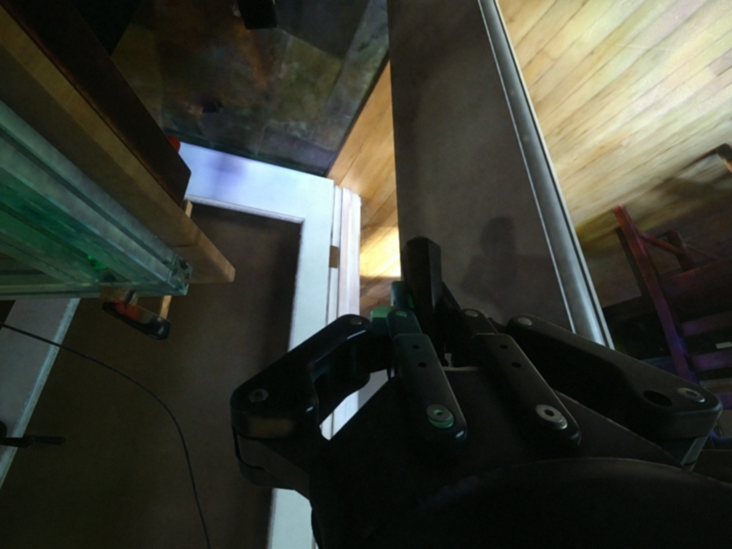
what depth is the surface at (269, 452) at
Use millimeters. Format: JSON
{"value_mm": 79}
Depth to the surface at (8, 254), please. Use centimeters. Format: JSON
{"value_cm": 29.1}
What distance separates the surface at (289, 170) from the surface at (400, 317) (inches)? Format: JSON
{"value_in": 46.4}
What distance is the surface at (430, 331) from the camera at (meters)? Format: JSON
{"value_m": 0.140}
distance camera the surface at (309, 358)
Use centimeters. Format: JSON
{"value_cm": 9.7}
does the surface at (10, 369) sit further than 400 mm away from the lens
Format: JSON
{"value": true}
